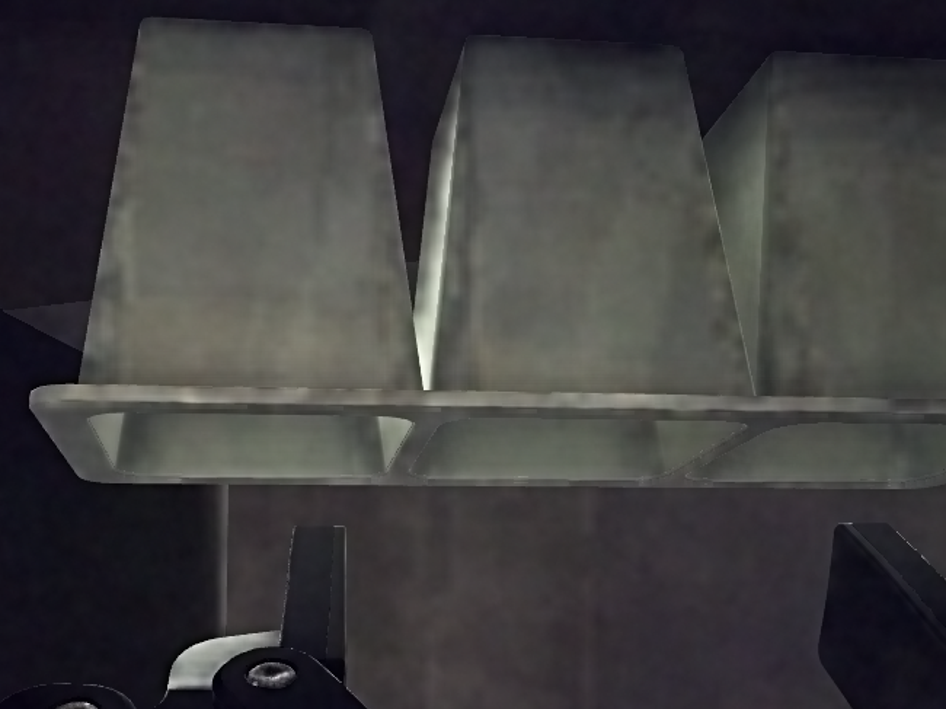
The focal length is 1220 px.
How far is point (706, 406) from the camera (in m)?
0.145
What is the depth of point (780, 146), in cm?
16.4
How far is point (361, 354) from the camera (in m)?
0.146
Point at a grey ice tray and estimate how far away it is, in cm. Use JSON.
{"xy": [633, 230], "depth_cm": 15.6}
